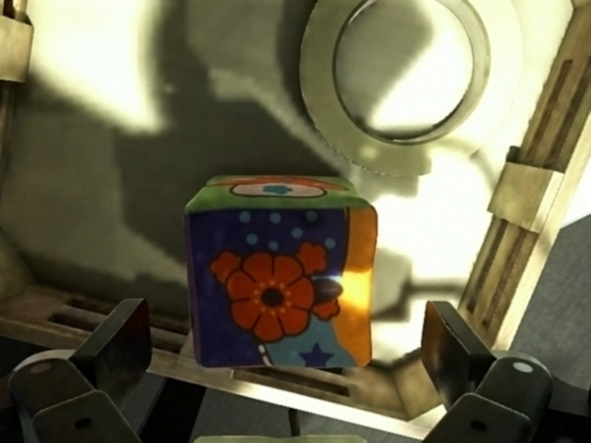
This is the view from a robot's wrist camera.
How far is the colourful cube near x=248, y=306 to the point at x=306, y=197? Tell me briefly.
About 5.3 cm, straight-line.

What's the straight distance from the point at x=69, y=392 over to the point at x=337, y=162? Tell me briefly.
Best guess: 19.2 cm.

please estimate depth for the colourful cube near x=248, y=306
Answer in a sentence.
The camera is 18.7 cm from the colourful cube near x=248, y=306.

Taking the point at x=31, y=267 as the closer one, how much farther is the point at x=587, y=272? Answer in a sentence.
The point at x=587, y=272 is 77.9 cm farther back.

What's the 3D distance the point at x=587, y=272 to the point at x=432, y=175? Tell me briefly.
Just about 101.5 cm.

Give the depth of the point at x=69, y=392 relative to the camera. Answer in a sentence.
Its depth is about 8.3 cm.

